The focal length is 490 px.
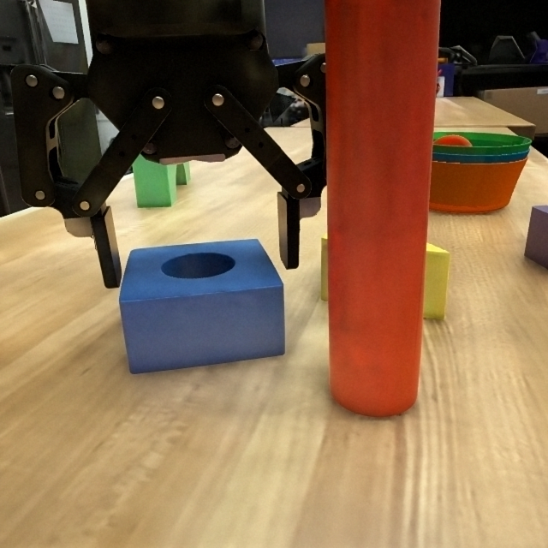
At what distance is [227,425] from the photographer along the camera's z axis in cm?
19.5

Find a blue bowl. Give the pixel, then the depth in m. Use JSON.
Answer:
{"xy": [494, 157], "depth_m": 0.438}

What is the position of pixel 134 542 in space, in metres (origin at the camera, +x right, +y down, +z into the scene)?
(-0.042, 0.080, 0.147)

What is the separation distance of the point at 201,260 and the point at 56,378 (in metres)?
0.095

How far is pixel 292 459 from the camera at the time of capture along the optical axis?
0.582 feet

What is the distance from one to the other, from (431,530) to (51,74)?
21.8 centimetres

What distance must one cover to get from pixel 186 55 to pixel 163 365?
139mm

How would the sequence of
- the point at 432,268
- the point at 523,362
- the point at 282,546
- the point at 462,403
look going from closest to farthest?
the point at 282,546 < the point at 462,403 < the point at 523,362 < the point at 432,268

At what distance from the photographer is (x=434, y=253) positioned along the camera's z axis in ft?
0.860

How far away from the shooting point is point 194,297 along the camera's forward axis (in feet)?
0.728

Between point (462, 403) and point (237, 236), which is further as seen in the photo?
point (237, 236)

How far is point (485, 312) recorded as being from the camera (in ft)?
0.923

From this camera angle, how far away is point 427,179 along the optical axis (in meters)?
0.171

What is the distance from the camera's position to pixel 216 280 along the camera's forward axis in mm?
236

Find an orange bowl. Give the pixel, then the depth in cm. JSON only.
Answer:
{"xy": [500, 181], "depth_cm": 45.4}

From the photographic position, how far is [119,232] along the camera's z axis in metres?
0.448

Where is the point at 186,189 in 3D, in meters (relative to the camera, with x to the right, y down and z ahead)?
(-0.109, -0.105, 0.613)

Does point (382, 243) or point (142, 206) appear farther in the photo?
point (142, 206)

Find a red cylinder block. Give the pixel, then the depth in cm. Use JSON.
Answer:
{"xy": [380, 101], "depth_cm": 15.5}

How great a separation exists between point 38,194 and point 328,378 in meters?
0.153

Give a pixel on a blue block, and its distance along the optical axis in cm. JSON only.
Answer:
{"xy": [177, 295], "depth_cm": 22.1}
